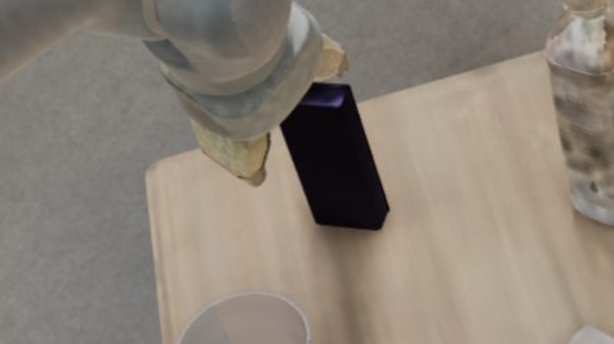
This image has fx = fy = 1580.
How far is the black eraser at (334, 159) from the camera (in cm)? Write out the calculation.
Real span ≈ 6.0 cm
Endpoints: (296, 172), (369, 148)
Span in the image = √((369 − 296)² + (172 − 148)²) = 77 px
Depth = focal length × real span ÷ span in the image = 1580 × 6.0 ÷ 77 = 123.1 cm
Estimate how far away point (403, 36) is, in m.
2.078
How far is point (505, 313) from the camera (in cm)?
113.5
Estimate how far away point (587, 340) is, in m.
1.070
